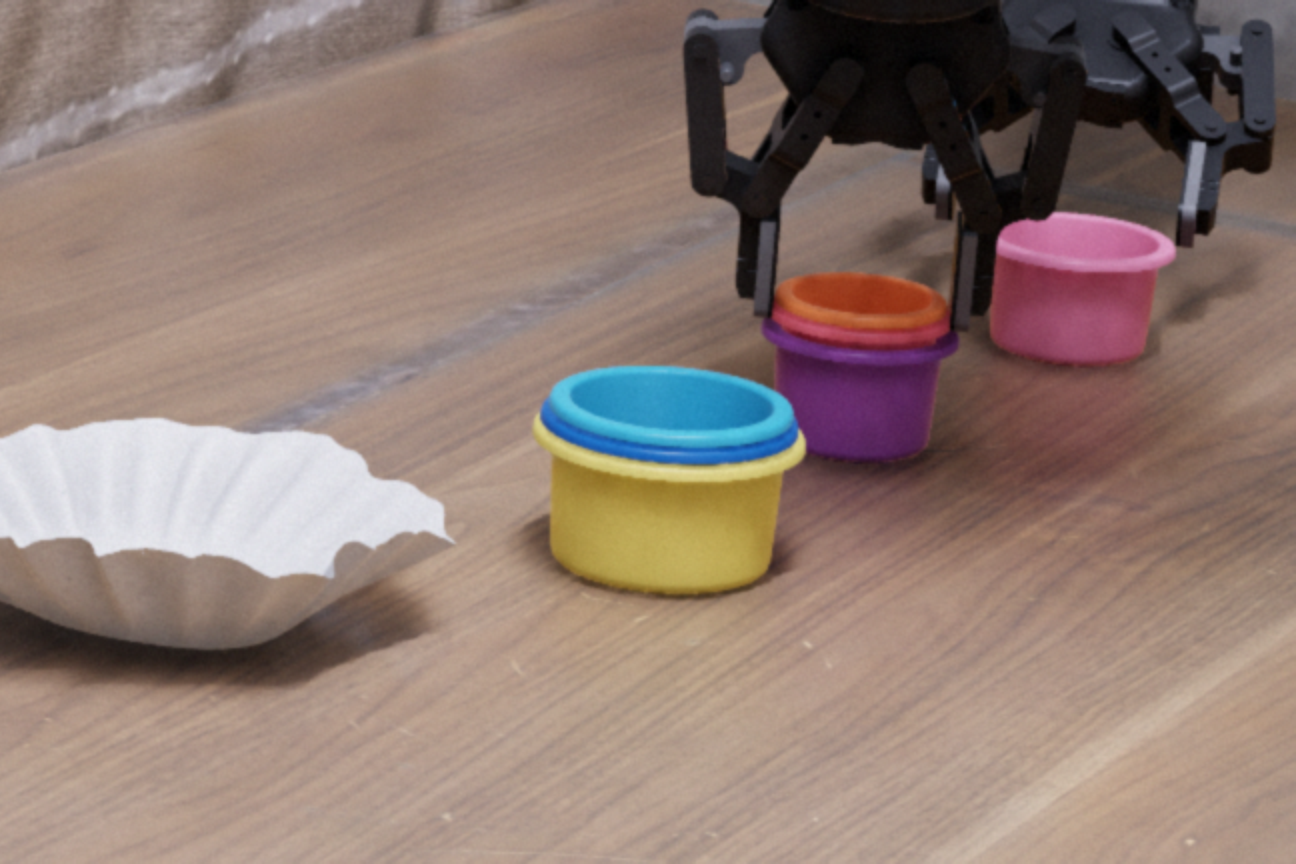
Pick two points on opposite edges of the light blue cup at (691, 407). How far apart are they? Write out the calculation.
Real size ≈ 7.7 cm
Edge pixels: (550, 396), (793, 416)
Size in pixels = √((793 - 550)² + (416 - 396)²) = 244 px
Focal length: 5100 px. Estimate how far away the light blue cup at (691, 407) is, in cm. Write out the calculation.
Depth = focal length · real size / size in pixels = 5100 · 7.7 / 244 = 160.9 cm
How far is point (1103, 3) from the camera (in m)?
1.992
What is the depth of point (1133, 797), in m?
1.470
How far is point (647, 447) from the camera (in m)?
1.593
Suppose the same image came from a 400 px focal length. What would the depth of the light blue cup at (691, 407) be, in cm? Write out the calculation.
Depth = focal length · real size / size in pixels = 400 · 7.7 / 244 = 12.6 cm
